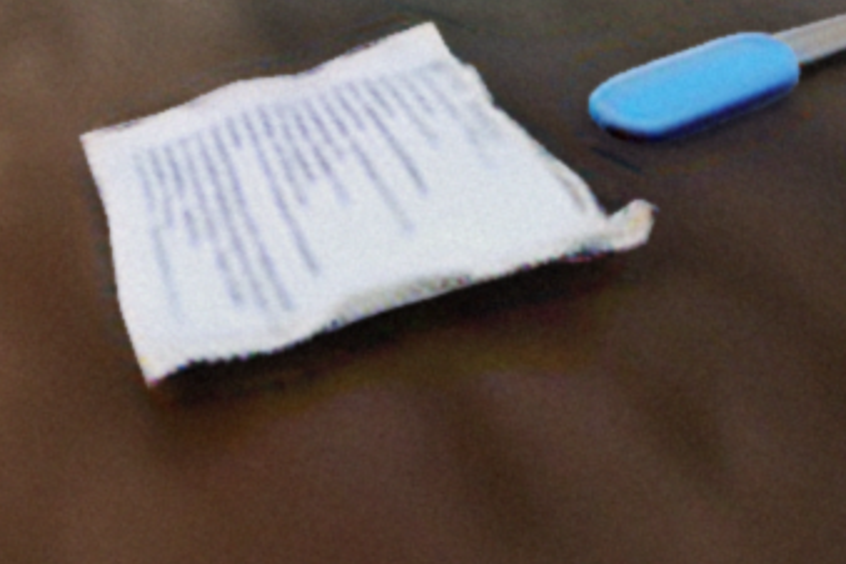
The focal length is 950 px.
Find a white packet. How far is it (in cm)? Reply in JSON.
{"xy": [228, 208], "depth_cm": 9.0}
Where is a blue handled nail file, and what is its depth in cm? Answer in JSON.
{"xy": [717, 91], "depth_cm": 11.4}
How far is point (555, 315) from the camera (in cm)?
8.8
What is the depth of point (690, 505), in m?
0.071
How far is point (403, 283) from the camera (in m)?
0.083
